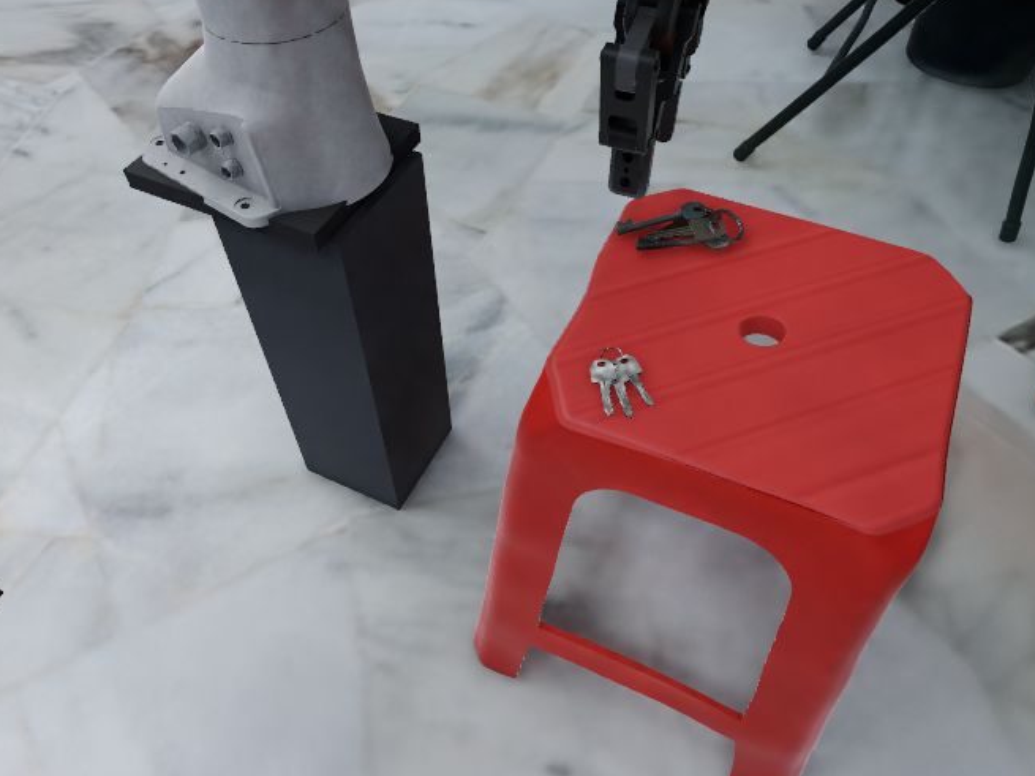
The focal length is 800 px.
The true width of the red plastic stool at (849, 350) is 27 cm.
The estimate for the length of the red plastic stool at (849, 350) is 45 cm.
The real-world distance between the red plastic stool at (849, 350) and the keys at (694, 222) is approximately 16 cm.
